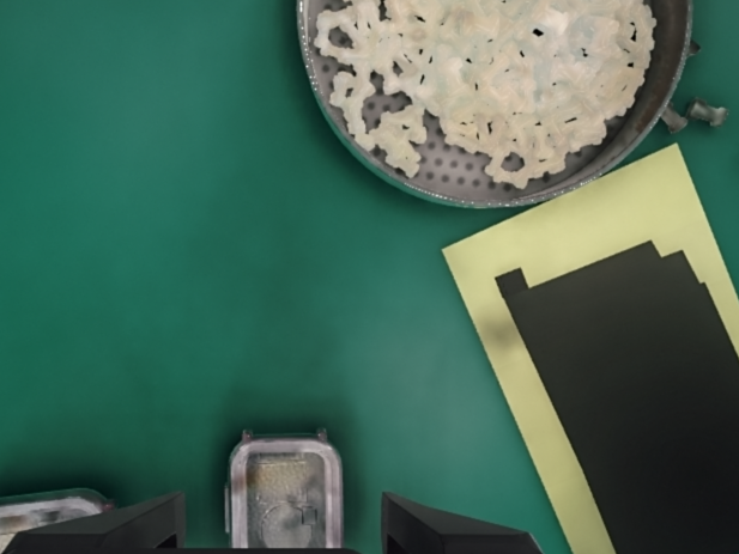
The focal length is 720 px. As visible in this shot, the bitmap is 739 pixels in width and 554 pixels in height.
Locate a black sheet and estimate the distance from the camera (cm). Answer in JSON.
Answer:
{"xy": [674, 488], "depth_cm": 23.9}

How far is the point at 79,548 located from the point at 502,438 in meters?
0.145

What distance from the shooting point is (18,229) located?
0.726ft

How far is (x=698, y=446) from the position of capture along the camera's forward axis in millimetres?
240

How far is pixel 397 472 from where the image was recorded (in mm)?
233

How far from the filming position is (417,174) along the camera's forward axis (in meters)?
0.232

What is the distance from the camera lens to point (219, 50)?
22.9 cm

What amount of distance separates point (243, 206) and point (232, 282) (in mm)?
25

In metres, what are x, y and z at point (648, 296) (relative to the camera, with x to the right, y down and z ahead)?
(0.088, 0.006, 0.239)

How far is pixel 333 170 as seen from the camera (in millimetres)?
232

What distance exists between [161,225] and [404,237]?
78 mm

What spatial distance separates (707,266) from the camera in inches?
9.52

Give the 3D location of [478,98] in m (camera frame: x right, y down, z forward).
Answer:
(0.033, -0.055, 0.230)

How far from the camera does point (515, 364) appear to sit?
0.771 feet

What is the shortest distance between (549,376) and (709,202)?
0.252 ft
